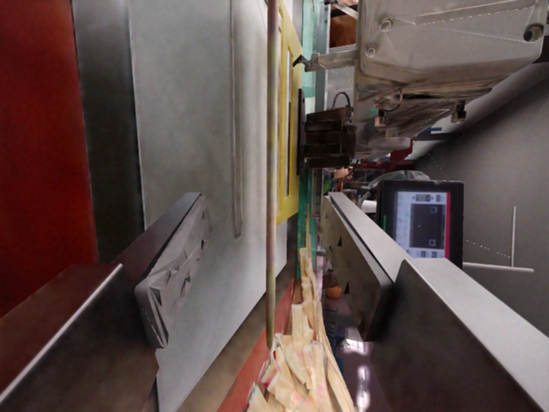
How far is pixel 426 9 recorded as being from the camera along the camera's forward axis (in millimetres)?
204

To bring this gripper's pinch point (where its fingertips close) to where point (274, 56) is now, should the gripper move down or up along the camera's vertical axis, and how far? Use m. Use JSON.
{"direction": "up", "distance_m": 0.043}

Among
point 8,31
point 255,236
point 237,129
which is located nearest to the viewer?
point 8,31

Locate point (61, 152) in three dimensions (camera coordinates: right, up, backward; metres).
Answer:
(-0.086, 0.022, -0.088)

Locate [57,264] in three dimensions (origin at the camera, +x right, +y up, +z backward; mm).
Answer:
(-88, -24, -89)

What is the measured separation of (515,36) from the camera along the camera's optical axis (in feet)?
0.622

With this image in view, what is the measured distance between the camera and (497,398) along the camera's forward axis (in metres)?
0.019

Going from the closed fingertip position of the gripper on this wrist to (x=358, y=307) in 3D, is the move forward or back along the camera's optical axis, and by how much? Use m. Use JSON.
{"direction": "back", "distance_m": 0.029}

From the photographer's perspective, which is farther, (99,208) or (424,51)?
(424,51)

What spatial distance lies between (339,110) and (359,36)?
9.7 centimetres

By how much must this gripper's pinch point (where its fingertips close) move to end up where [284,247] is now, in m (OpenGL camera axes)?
(0.020, -0.070, -0.315)

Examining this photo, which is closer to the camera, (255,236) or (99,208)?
(99,208)

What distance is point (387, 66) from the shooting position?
22.0 cm

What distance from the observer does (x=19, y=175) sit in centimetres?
7.7

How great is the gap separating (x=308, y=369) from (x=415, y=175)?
415 mm

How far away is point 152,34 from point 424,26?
0.783 feet

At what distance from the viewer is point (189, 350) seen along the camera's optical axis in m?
0.162

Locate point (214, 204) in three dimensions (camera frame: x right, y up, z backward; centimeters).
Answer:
(-5.0, 0.1, -18.3)

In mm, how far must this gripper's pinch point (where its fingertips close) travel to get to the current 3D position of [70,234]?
86

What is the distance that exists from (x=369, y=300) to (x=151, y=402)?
0.564ft

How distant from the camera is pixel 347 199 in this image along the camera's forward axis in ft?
0.216

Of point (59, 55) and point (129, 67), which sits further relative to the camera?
point (129, 67)

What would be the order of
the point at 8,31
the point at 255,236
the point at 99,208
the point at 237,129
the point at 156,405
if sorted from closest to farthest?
1. the point at 8,31
2. the point at 99,208
3. the point at 156,405
4. the point at 237,129
5. the point at 255,236

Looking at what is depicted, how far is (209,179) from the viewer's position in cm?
17.4

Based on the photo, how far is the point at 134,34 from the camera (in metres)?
0.110

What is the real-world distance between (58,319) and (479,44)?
1.029ft

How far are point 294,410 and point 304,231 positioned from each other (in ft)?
1.107
